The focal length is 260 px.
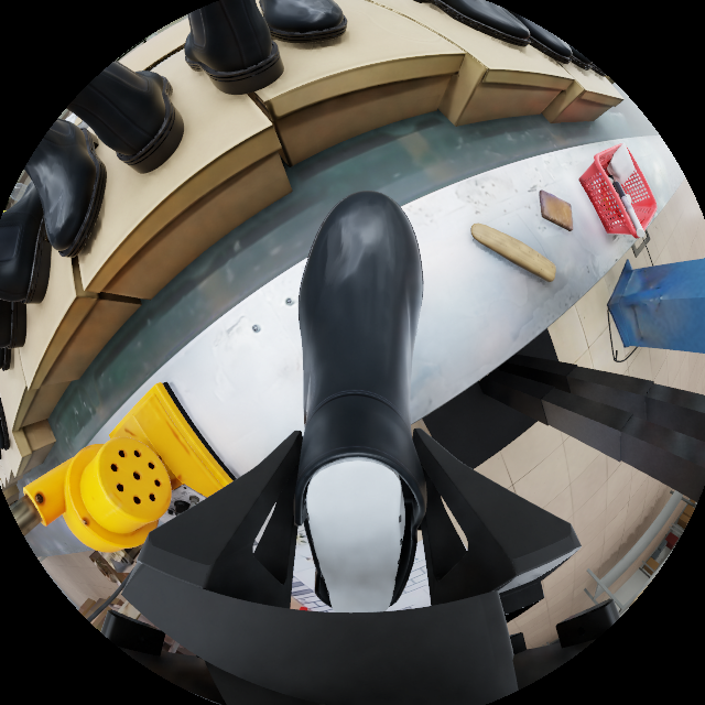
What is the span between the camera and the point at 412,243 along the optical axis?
165 millimetres

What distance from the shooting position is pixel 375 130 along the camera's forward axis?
0.880 feet

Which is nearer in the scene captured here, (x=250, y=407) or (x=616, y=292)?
(x=250, y=407)

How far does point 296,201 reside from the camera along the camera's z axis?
0.913 ft

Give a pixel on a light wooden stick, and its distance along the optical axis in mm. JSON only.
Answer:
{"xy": [532, 263], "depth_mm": 258}

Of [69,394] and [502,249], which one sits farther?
[69,394]

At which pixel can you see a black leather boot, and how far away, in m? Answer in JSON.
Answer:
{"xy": [361, 257], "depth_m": 0.154}

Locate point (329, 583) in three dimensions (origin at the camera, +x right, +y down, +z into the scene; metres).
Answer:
(-0.009, 0.091, 0.073)

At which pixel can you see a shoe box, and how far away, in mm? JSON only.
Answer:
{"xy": [469, 100], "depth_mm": 204}

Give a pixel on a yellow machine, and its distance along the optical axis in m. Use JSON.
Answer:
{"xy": [139, 457], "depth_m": 0.183}

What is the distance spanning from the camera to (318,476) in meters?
0.060

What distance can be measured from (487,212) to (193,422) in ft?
1.539

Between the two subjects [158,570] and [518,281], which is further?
[518,281]

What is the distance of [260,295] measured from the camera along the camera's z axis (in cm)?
27.4

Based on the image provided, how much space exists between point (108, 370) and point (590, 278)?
801mm

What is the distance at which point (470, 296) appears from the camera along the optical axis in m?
0.279

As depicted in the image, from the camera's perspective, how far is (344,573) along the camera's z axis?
0.072 metres

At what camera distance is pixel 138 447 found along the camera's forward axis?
189mm

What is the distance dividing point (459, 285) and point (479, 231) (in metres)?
0.071

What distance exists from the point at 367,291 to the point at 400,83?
293mm

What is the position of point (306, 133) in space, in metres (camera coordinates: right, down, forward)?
(-0.054, -0.256, 0.225)
